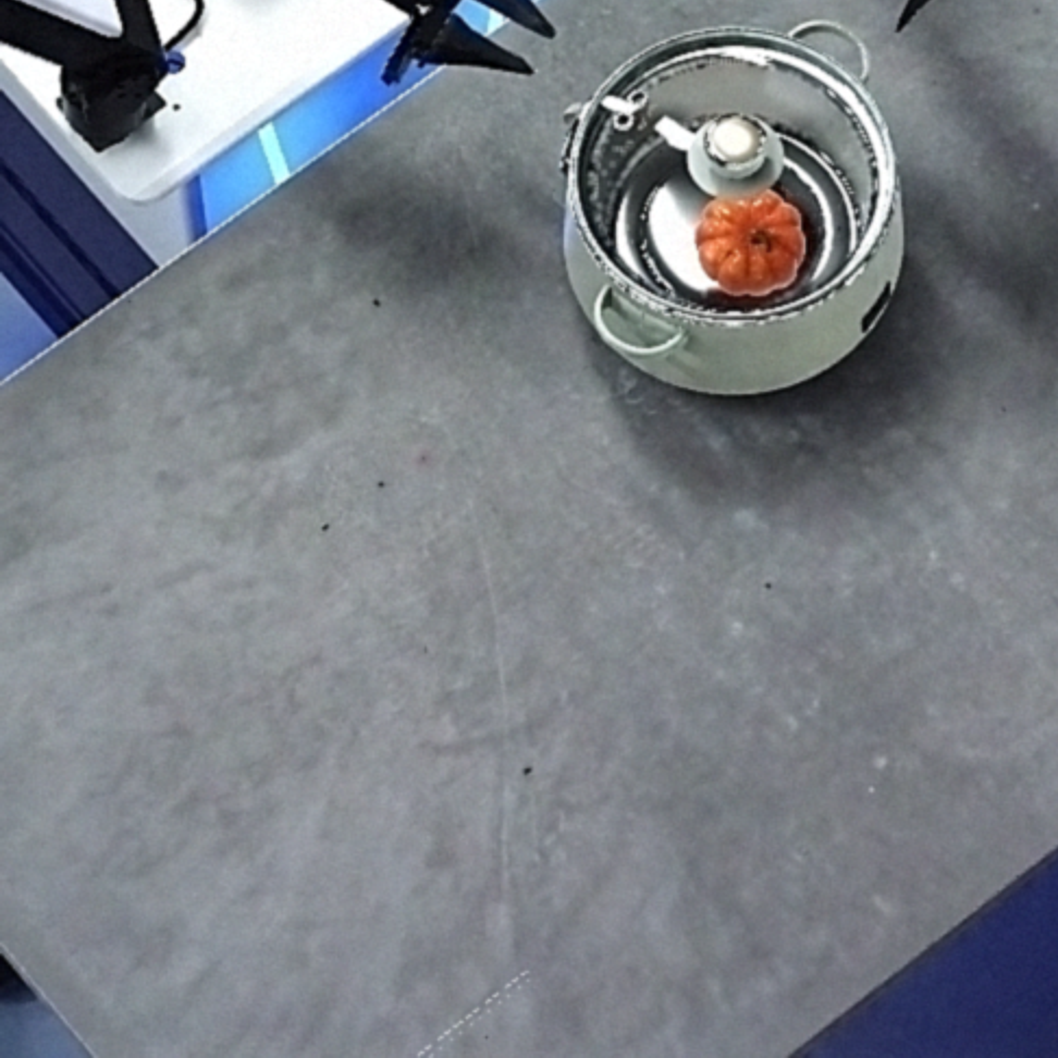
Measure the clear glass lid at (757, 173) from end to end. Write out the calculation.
Physical size: about 23.6 cm
Edges: (568, 173), (896, 173)
Size in the image = 896 - 568 = 328 px
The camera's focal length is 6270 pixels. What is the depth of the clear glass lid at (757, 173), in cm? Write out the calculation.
Distance from the camera = focal length * physical size / size in the image = 6270 * 23.6 / 328 = 451.1 cm
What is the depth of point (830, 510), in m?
4.555
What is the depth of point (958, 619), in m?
4.518
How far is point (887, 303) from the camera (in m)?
4.590
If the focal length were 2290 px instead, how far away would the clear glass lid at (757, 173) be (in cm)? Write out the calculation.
Distance from the camera = focal length * physical size / size in the image = 2290 * 23.6 / 328 = 164.8 cm
